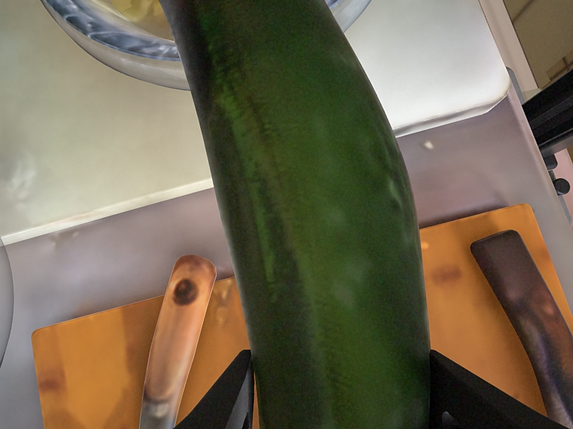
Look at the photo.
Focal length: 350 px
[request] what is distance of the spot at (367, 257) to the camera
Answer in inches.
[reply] It's 3.1 inches away.
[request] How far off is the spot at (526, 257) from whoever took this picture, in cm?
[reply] Depth: 20.9 centimeters.
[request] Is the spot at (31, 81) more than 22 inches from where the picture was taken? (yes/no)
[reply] No
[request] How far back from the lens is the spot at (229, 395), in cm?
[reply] Close to 6.7 centimeters.
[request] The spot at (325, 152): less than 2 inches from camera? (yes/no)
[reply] No
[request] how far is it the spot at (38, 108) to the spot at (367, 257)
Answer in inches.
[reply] They're about 10.6 inches apart.
